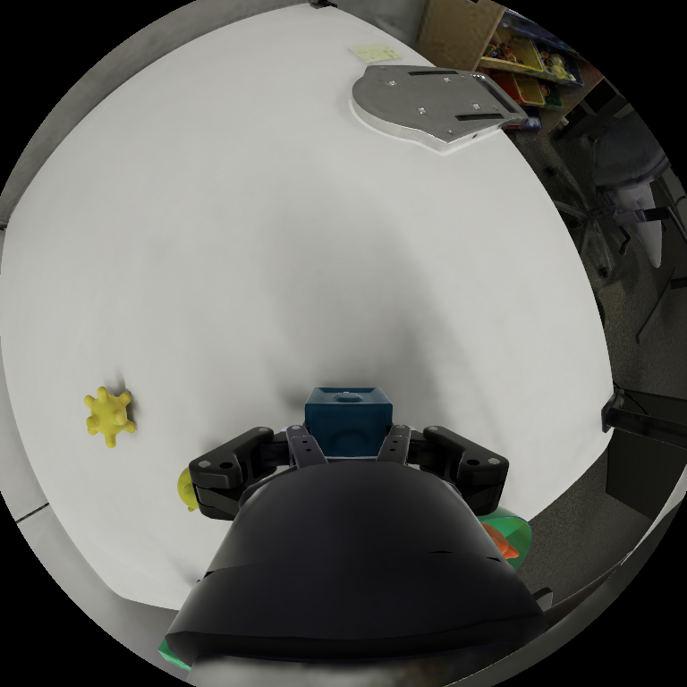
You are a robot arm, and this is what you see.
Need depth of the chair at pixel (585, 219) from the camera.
I'd estimate 0.718 m.
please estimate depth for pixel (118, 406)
0.210 m or so.
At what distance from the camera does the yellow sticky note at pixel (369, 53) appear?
Somewhere near 0.230 m.
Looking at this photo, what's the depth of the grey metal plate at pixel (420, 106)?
It's roughly 0.214 m from the lens.
